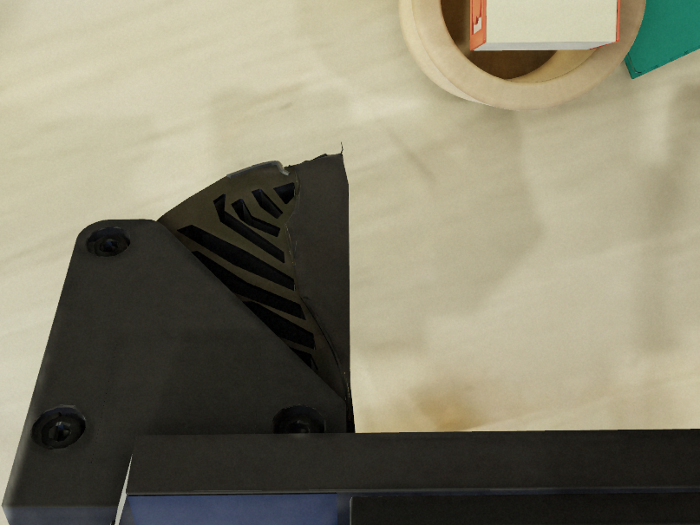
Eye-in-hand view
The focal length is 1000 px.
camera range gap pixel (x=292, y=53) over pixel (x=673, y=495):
8.0 inches.
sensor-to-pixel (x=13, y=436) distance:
12.9 inches.
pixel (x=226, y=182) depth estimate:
7.3 inches.
